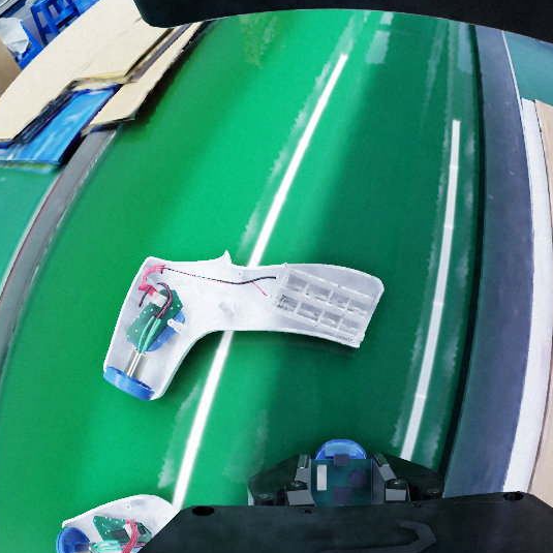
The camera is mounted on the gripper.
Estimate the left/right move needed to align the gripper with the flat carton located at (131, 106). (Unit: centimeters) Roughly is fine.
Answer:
left by 18
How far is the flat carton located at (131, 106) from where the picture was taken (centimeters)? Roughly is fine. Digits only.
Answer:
24
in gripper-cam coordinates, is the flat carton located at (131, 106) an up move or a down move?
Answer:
up
